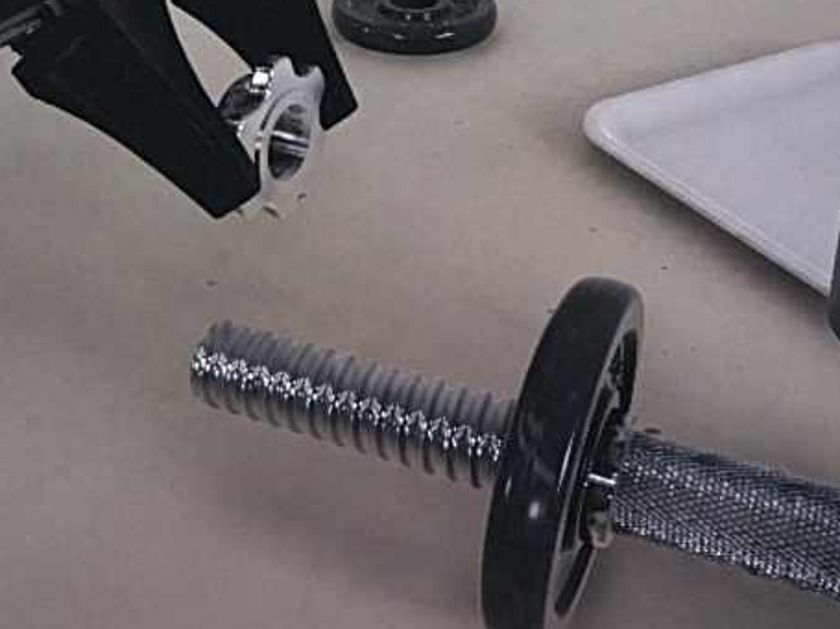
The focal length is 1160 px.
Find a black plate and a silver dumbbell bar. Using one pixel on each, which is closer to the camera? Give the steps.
Black plate: at (554, 441), depth: about 24.3 cm
Silver dumbbell bar: at (634, 491), depth: about 26.9 cm
Comparison: 24.3 < 26.9
Answer: black plate
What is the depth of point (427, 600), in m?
0.308
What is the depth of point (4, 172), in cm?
50.5
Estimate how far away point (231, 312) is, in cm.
41.8
